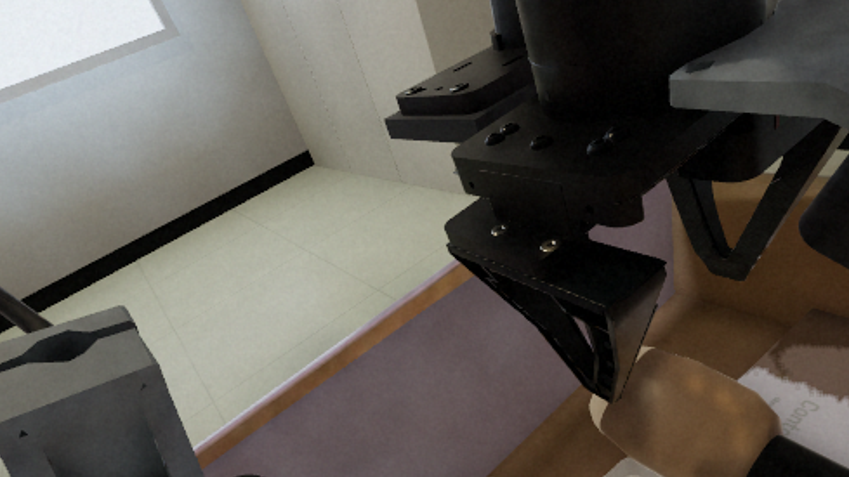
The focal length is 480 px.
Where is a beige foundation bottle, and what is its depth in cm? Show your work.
Pixel: (664, 432)
Endpoints: (654, 471), (713, 369)
Span in the image = √((713 - 654)² + (471 - 369)²) = 118 px
Real span ≈ 5.0 cm
Distance from the camera = focal length × real span / span in the image = 480 × 5.0 / 118 = 20.3 cm
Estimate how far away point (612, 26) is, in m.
0.11
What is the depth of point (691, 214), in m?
0.20
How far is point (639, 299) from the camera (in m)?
0.12
